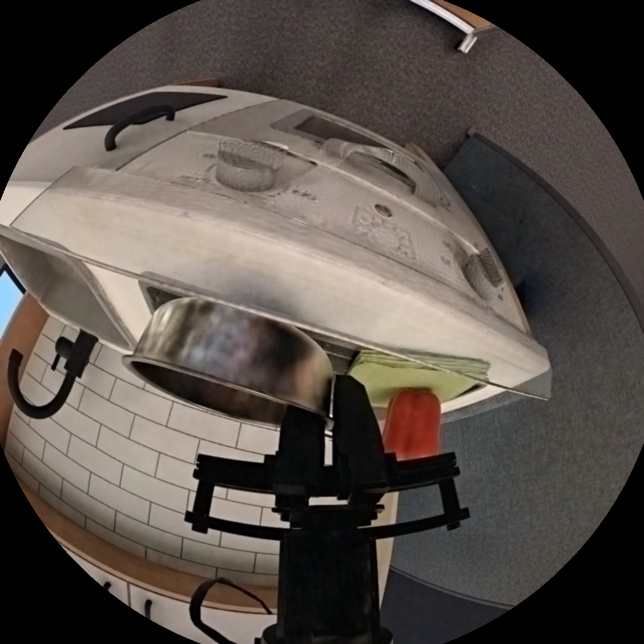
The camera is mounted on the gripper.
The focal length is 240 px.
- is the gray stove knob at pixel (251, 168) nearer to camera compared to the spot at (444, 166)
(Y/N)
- Y
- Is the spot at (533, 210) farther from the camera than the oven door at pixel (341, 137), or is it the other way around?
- the spot at (533, 210)
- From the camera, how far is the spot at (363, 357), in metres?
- around 0.137 m
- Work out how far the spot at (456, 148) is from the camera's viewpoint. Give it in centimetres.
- around 49.4 cm
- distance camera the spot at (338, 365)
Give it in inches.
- around 6.3 in
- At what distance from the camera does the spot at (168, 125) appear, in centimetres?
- around 13.0 cm
